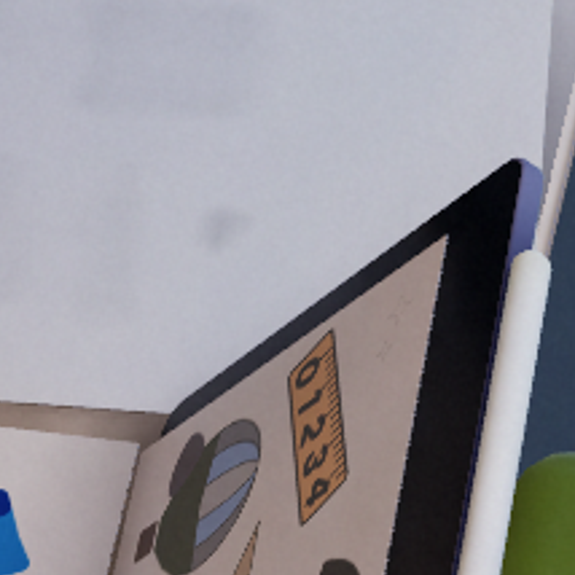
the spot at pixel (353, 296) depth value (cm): 153
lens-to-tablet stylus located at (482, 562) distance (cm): 137
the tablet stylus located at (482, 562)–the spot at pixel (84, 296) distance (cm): 29
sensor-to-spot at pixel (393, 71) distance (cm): 169
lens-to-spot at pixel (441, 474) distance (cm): 142
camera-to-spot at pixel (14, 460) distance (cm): 159
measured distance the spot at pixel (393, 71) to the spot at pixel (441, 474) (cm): 30
